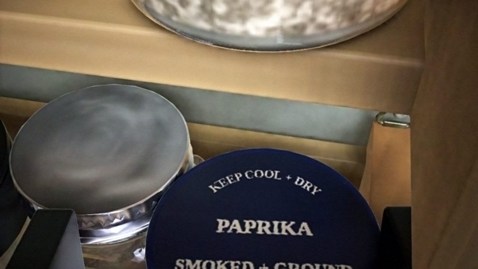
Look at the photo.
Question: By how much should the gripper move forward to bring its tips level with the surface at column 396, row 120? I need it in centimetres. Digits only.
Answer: 5

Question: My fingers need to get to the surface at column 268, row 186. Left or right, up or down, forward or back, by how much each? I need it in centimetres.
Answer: 1 to the right, 0 up, 1 forward

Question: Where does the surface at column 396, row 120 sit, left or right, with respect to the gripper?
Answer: right

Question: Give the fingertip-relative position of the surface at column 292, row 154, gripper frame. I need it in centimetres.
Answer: 1 to the right, 1 up, 2 forward

